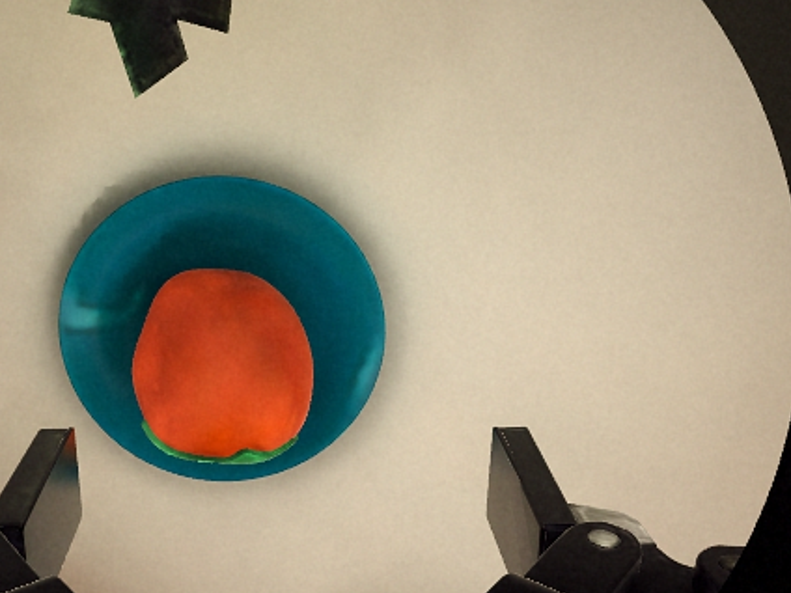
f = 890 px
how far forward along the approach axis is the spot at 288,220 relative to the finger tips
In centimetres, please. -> 7.7 cm.
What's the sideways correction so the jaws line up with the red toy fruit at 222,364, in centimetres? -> 1.7 cm left.
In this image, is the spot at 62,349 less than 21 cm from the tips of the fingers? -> Yes.
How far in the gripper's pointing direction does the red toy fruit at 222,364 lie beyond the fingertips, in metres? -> 0.038 m.
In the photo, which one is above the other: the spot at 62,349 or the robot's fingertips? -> The spot at 62,349.
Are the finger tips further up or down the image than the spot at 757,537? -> Up.
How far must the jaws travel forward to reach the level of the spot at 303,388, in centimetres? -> 4.9 cm.
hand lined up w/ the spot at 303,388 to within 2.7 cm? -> Yes.
